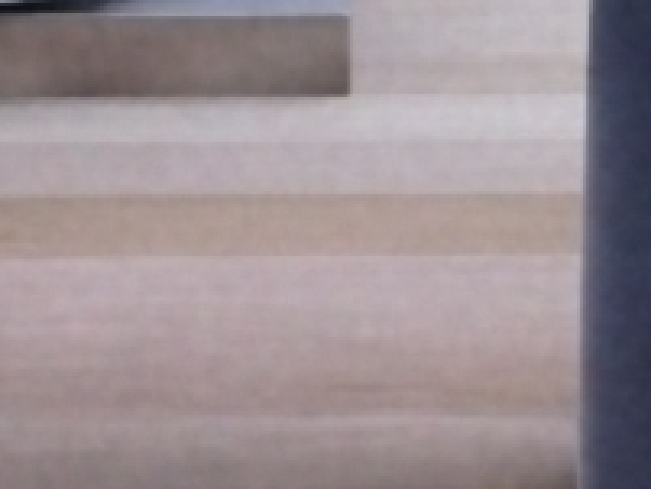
[request] What's nearer the camera in this picture, the point at (607,454) or the point at (147,302)?
[reply] point at (607,454)
[request] I'm checking: the point at (59,254) further than 0.6 m from the camera?
[reply] nope
[request] What depth would a depth sensor at the camera report for the point at (649,445) (metres)? No need to be exact.
[reply] 0.29
[request] Looking at this photo, what's the depth of the point at (636,208) (metres)? No need to be exact.
[reply] 0.28
[request] Using depth, how far is the point at (607,454) from the point at (166,157) (metres)? No need to be exact.
[reply] 0.20
[request] How far away from the viewer does the point at (166,157) sit (metres)? No need to be exact.
[reply] 0.48
